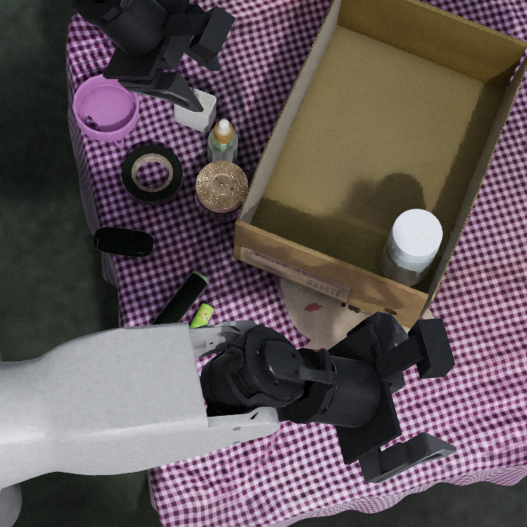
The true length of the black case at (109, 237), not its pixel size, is 0.06 m.
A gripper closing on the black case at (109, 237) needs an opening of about 0.03 m.
